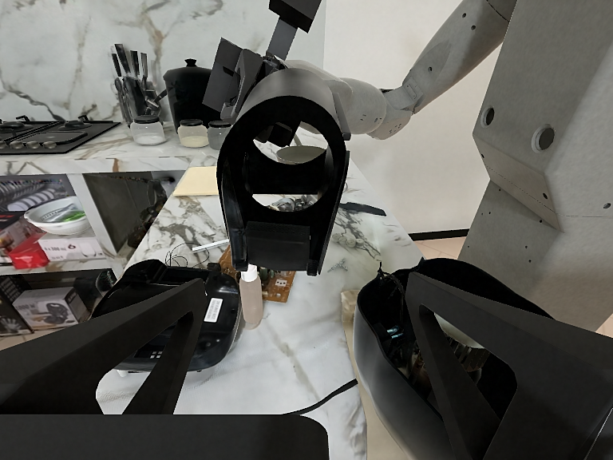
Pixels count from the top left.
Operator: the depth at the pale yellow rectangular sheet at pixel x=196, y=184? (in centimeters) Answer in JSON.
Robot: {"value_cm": 86.1}
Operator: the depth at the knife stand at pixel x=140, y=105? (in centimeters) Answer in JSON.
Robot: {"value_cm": 139.6}
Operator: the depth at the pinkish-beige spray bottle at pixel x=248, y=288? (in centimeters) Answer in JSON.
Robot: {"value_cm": 39.6}
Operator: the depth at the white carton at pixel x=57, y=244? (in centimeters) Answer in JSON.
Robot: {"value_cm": 125.0}
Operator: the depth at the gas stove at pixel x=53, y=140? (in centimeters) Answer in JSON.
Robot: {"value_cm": 118.1}
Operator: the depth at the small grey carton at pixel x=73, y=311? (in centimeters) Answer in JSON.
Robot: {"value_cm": 154.9}
